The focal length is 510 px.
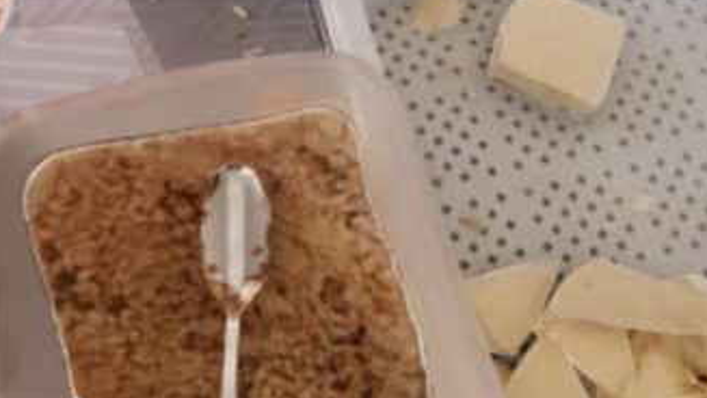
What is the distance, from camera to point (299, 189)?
0.202m

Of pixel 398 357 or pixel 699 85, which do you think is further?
pixel 699 85

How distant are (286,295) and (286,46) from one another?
132 mm

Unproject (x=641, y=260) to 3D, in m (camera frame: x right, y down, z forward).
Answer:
(0.125, 0.028, 0.273)

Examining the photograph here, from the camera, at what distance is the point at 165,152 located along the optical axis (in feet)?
0.616

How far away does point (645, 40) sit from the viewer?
0.992ft

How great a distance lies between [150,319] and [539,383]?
0.153 meters

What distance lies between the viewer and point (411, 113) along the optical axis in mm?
265

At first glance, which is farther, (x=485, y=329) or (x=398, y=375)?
(x=485, y=329)

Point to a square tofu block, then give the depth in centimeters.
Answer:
[574, 57], 27.1 centimeters

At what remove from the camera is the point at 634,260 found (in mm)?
272

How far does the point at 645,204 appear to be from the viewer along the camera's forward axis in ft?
0.920

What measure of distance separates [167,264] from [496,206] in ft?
0.512

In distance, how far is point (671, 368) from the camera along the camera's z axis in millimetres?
244

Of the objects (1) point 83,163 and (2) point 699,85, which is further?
(2) point 699,85

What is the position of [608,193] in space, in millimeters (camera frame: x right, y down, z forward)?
(114, -3, 278)

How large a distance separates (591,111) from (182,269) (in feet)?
0.673

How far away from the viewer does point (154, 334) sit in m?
0.196
